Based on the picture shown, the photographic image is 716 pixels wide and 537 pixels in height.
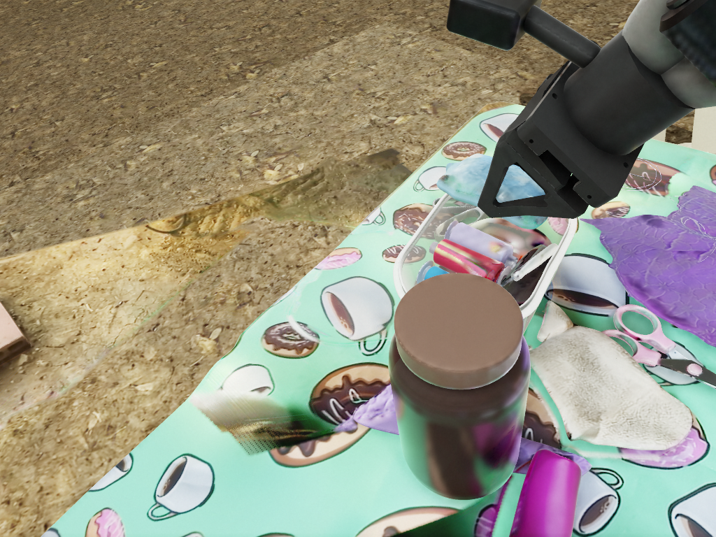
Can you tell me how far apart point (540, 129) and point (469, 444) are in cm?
17.3

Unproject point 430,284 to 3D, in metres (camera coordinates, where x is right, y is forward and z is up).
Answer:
(0.039, 0.309, -0.009)

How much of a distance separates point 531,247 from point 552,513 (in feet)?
0.697

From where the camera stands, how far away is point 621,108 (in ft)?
0.978

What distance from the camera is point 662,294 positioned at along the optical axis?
1.493 ft

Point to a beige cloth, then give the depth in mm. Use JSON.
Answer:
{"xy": [603, 384], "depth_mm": 405}

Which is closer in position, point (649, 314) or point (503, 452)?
point (503, 452)

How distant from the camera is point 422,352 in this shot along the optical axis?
279mm

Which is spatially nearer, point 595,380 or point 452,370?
point 452,370

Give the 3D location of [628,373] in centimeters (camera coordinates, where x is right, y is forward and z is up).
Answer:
(19.0, 40.2, -7.4)

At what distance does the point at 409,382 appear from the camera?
0.295m

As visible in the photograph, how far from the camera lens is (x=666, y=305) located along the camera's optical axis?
447mm

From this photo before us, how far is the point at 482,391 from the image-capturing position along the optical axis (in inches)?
11.13

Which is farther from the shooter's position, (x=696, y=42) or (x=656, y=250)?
(x=656, y=250)

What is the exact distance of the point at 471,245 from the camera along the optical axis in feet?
1.511

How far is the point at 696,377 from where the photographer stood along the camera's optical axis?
0.398 m

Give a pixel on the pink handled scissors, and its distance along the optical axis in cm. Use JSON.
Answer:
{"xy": [647, 354], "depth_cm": 41.5}

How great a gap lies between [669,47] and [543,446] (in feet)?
0.817

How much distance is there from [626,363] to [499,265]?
0.370ft
